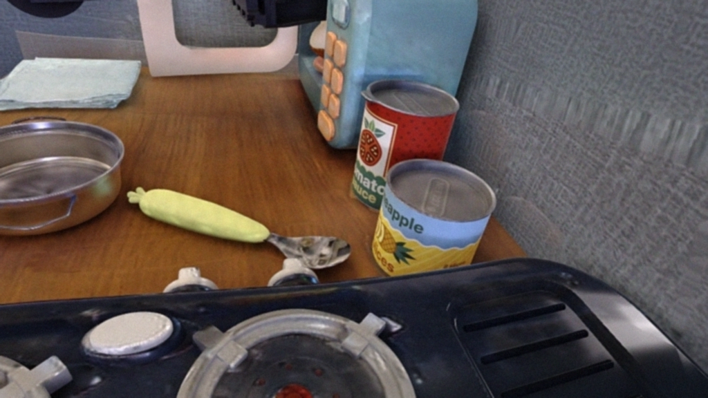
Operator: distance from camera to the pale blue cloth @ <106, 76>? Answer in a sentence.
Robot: The pale blue cloth @ <106, 76> has a depth from the camera of 0.428 metres.
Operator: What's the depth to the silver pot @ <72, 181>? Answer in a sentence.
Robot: From the lens, the silver pot @ <72, 181> is about 0.295 metres away.
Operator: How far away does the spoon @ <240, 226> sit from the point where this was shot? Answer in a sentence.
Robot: The camera is separated from the spoon @ <240, 226> by 0.264 metres.
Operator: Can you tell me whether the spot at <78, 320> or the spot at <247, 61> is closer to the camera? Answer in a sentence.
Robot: Of the spot at <78, 320> and the spot at <247, 61>, nearest the camera position is the spot at <78, 320>.
